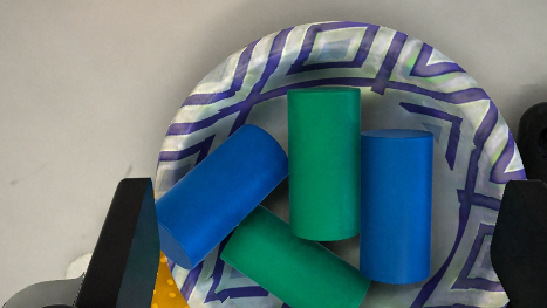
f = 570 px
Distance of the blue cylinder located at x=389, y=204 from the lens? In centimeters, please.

I'd estimate 22.5 centimetres.

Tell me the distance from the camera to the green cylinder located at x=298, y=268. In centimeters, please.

I'd estimate 23.5 centimetres.

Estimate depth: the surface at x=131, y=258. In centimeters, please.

Roughly 9.7 centimetres from the viewpoint.

